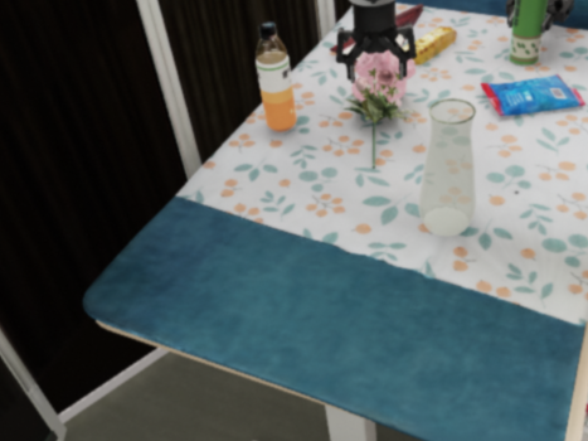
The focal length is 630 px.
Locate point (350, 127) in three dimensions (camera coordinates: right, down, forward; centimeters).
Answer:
(11.4, -18.5, 125.4)

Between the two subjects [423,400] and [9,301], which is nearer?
[423,400]

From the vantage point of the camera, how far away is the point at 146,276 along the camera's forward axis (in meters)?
1.004

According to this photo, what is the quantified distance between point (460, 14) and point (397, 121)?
51.9 cm

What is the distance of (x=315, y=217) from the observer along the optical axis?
3.480 feet

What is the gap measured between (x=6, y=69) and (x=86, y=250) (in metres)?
0.453

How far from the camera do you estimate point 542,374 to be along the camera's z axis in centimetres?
77.9

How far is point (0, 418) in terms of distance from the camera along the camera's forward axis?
56.69 inches

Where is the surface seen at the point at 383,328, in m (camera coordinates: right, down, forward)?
(0.124, 0.149, 0.867)

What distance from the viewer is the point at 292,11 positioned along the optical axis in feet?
6.589

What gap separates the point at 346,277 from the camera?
0.947 metres

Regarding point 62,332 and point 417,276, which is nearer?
point 417,276

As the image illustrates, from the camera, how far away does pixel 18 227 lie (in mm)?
1338

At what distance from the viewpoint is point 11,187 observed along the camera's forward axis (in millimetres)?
1290

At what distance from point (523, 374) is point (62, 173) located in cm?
100.2

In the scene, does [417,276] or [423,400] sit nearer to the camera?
[423,400]

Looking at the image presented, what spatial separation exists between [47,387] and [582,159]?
4.351 feet
